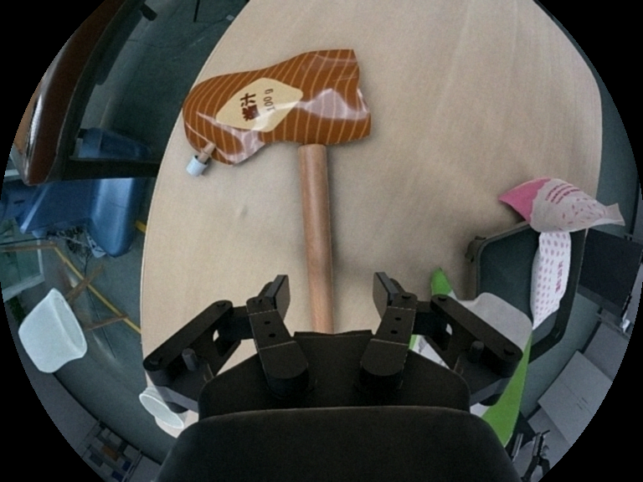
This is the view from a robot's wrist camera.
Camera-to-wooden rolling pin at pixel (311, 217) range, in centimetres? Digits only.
19.5

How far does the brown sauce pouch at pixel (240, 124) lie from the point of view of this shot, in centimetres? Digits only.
18.6

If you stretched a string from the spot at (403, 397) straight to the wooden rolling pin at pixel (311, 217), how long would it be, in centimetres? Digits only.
16.4

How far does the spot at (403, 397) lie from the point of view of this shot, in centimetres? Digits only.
4.7

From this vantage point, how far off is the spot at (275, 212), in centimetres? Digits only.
21.9

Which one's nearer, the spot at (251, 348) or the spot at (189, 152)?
spot at (189, 152)

